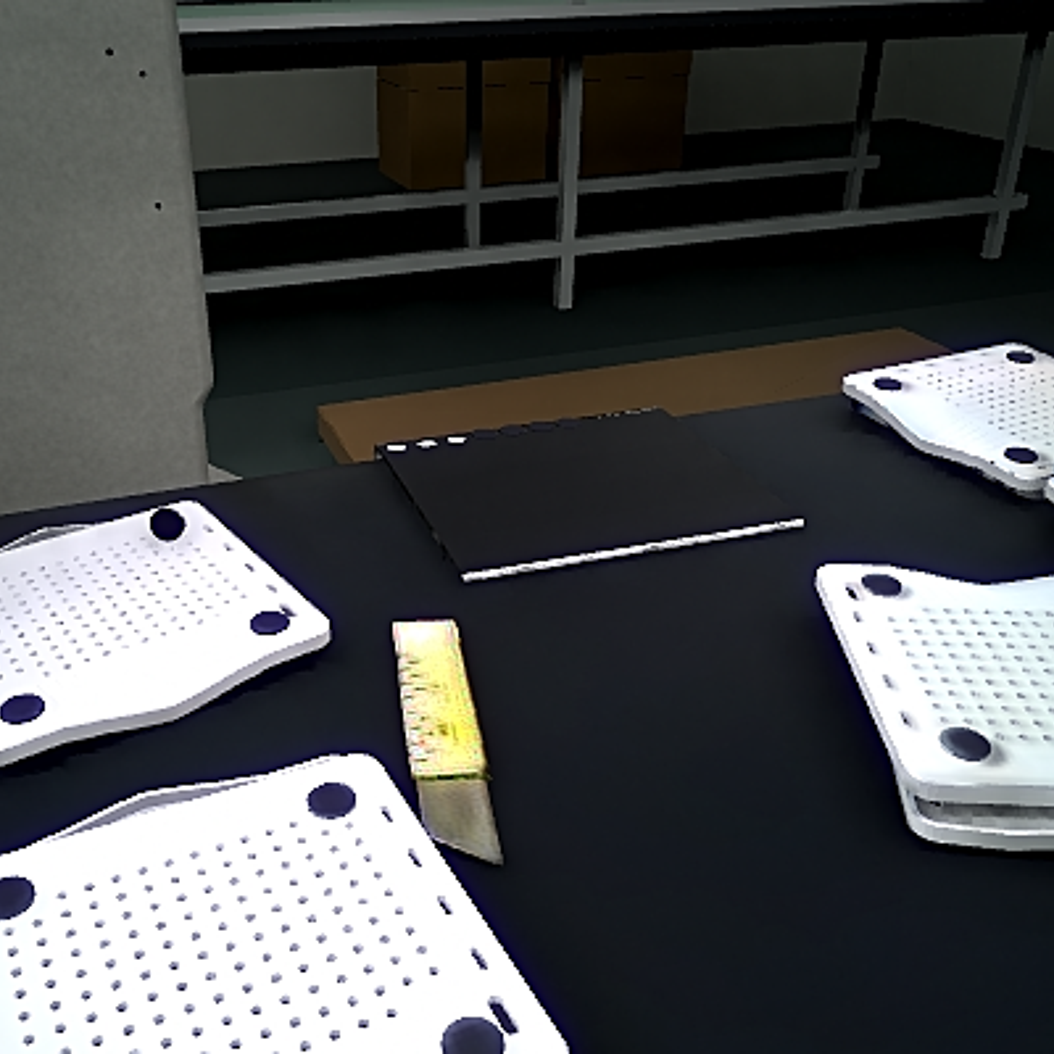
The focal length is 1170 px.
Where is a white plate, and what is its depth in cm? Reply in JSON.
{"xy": [64, 599], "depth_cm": 35.9}
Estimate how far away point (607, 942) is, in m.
0.253
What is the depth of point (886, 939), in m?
0.253
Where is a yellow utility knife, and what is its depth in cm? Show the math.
Location: (457, 794)
Endpoints: (408, 749), (482, 737)
Apparent size = sqrt((482 - 408)^2 + (749 - 737)^2) = 75 px
Real size ≈ 2.0 cm
Depth = focal length * real size / apparent size = 1170 * 2.0 / 75 = 31.2 cm
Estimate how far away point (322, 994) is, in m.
0.225
